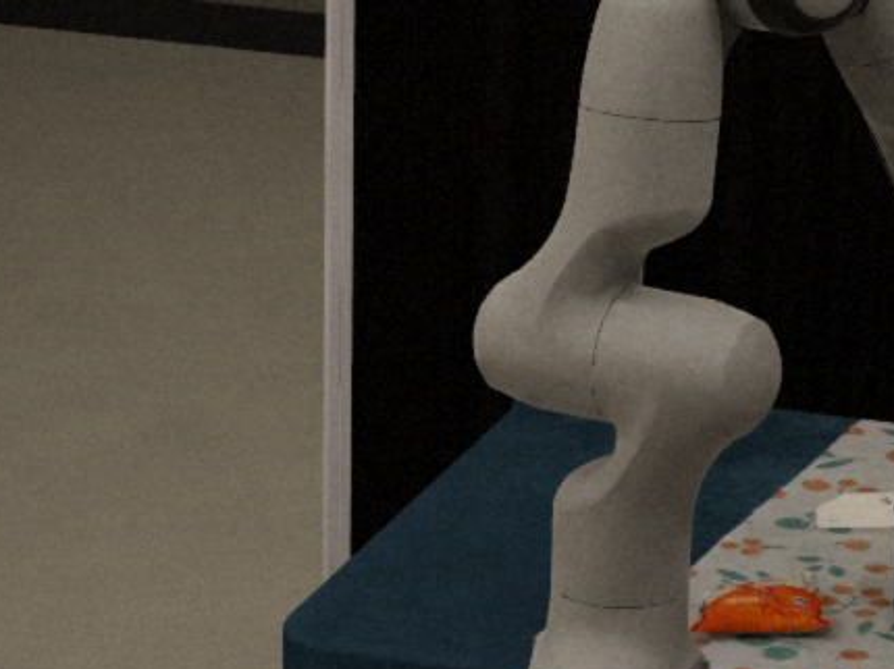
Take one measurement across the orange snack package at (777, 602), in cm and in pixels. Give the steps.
True size ≈ 10.8 cm
Opposite edges: (700, 610), (820, 598)
Apparent size = √((820 - 700)² + (610 - 598)²) = 121 px
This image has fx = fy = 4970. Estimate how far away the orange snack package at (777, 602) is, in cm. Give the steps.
Distance from the camera = focal length × true size / apparent size = 4970 × 10.8 / 121 = 443.6 cm
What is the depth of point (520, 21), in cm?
516.3
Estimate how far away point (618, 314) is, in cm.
385.8
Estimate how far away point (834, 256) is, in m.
5.201
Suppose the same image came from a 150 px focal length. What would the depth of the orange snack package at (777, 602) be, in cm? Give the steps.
Distance from the camera = focal length × true size / apparent size = 150 × 10.8 / 121 = 13.4 cm
